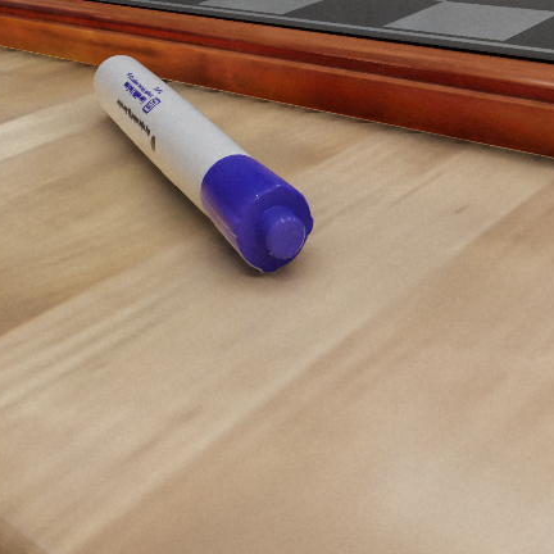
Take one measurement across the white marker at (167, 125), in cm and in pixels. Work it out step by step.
True size ≈ 1.8 cm
Opposite edges: (143, 152), (188, 102)
Size in pixels = √((188 - 143)² + (152 - 102)²) = 67 px
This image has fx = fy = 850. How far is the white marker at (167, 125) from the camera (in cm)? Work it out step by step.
Distance = focal length × true size / size in pixels = 850 × 1.8 / 67 = 22.8 cm
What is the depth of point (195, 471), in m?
0.125
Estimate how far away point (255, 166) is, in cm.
17.7
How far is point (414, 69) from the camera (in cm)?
23.6
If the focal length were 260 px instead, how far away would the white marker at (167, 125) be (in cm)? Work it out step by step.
Distance = focal length × true size / size in pixels = 260 × 1.8 / 67 = 7.0 cm
